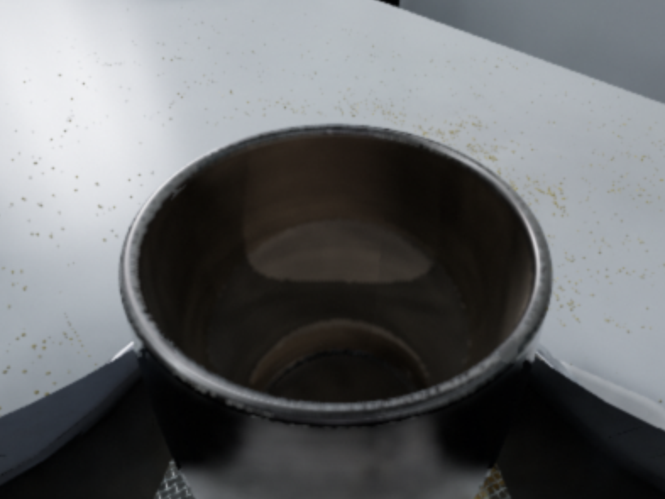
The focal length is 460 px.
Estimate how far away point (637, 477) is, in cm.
6.1
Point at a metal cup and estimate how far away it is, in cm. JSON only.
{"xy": [318, 334], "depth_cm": 14.1}
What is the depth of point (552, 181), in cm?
37.8
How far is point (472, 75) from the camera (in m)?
0.531
